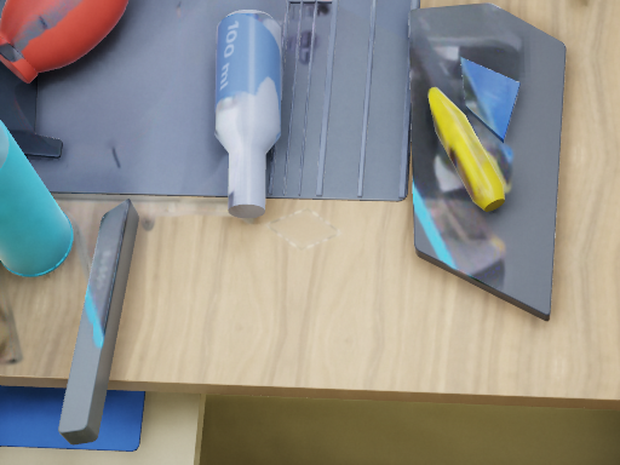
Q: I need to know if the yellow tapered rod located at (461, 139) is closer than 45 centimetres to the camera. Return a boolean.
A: false
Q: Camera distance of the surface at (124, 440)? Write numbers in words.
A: ninety-nine centimetres
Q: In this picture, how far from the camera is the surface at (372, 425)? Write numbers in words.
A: one hundred twelve centimetres
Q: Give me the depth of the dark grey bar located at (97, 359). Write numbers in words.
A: eighty-nine centimetres
